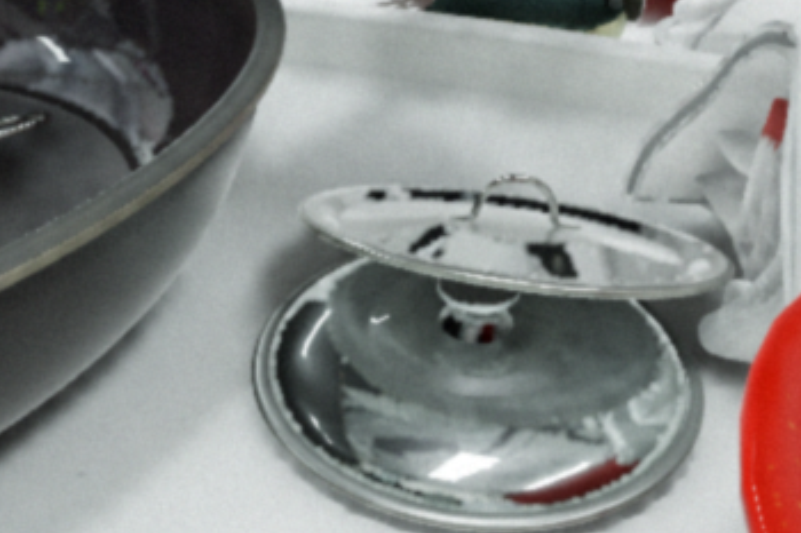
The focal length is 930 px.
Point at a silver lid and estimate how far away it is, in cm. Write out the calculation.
Position in the image: (596, 257)
Endpoints: (300, 205), (729, 258)
Size in the image = √((729 - 300)² + (258 - 205)²) = 432 px
Actual size ≈ 9.8 cm
Depth = focal length · actual size / size in the image = 930 · 9.8 / 432 = 21.1 cm
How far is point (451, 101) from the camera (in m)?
0.325
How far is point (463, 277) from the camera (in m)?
0.172
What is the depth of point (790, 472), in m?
0.099
